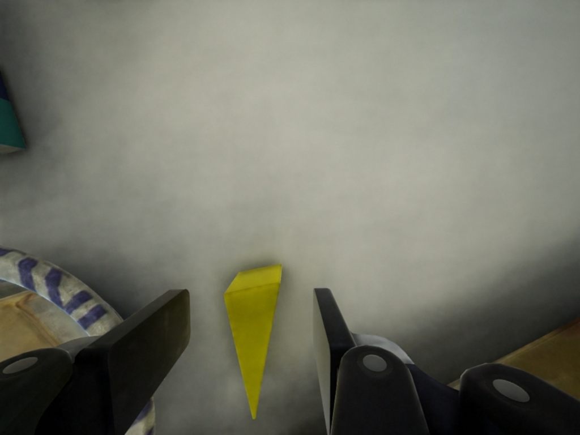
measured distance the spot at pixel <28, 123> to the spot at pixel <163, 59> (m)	0.081
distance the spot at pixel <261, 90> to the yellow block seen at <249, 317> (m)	0.113
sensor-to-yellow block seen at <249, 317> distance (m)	0.096
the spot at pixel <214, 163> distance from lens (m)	0.121
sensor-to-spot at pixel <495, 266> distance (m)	0.125
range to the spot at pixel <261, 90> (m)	0.119
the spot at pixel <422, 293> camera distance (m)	0.126
